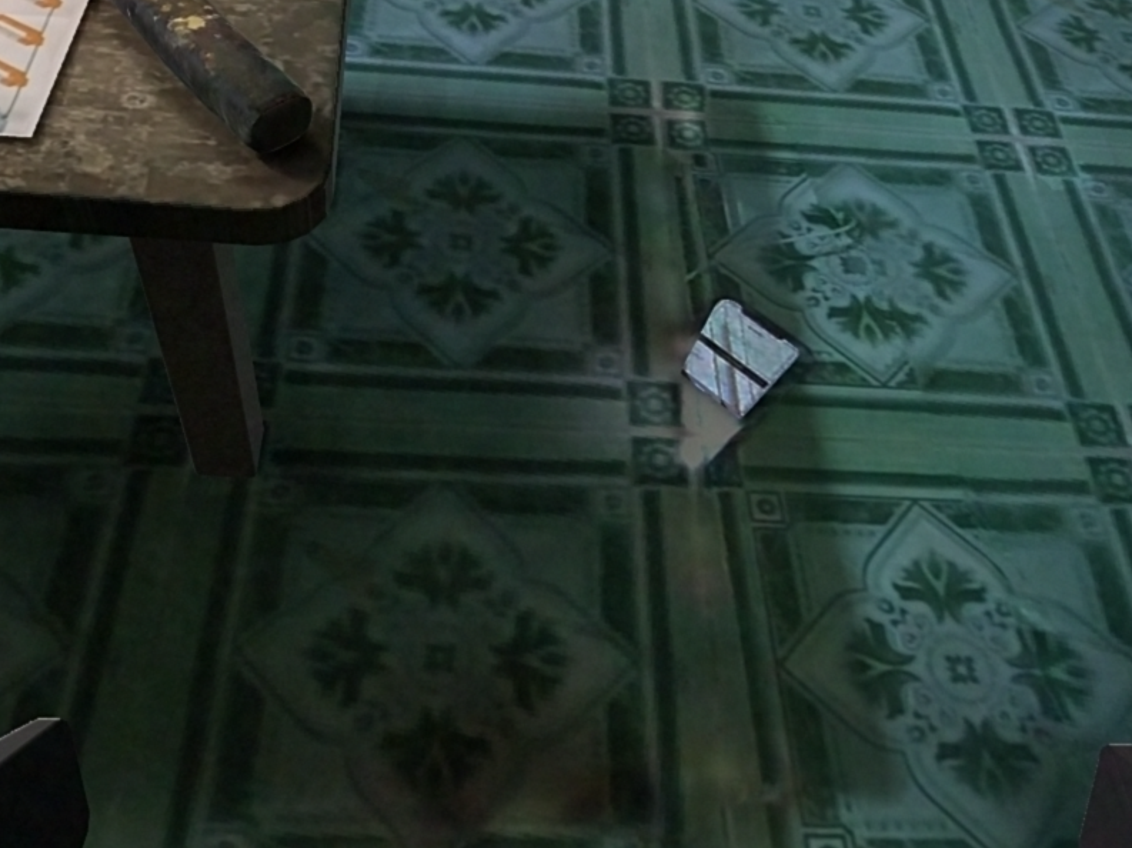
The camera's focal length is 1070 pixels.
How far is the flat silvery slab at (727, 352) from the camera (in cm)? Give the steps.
True span ≈ 6.6 cm
Edge pixels: (701, 332), (770, 385)
Span in the image = sqrt((770 - 701)^2 + (385 - 332)^2) = 87 px
Distance = focal length * true span / span in the image = 1070 * 6.6 / 87 = 81.2 cm
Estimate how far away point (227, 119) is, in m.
0.424
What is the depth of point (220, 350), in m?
0.592
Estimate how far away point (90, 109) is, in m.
0.438
